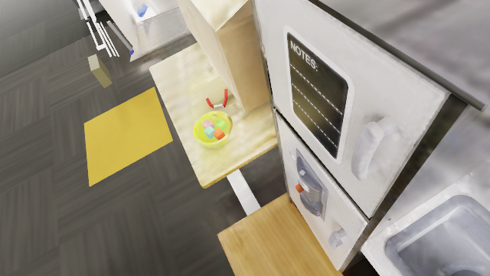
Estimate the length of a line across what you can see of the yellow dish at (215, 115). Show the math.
Physical span ≈ 12.8 cm
Edges: (193, 129), (232, 129)
Span in the image = 232 − 193 = 39 px
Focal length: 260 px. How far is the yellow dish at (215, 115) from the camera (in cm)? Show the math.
Depth = focal length × physical span ÷ span in the image = 260 × 12.8 ÷ 39 = 85.3 cm
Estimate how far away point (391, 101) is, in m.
0.22
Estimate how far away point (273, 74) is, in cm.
46.1
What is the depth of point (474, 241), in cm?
48.0
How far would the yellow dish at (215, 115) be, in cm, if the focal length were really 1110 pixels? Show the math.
Depth = focal length × physical span ÷ span in the image = 1110 × 12.8 ÷ 39 = 364.3 cm
